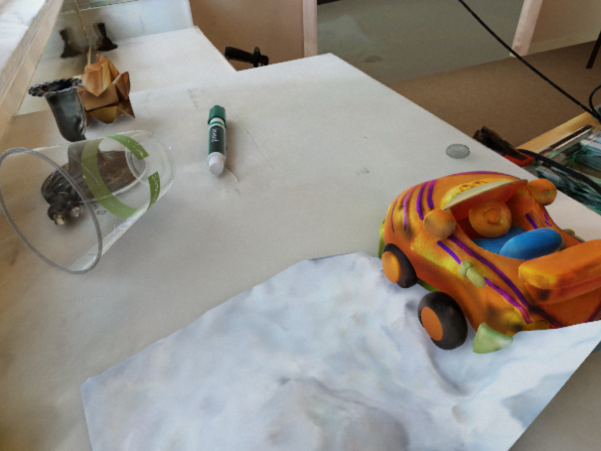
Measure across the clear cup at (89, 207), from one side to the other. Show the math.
Actual size ≈ 8.4 cm
Opposite edges: (80, 141), (98, 264)
Size in the image = √((98 − 80)² + (264 − 141)²) = 124 px
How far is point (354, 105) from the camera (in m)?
0.46
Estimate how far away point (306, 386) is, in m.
0.18
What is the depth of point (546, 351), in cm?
16.4
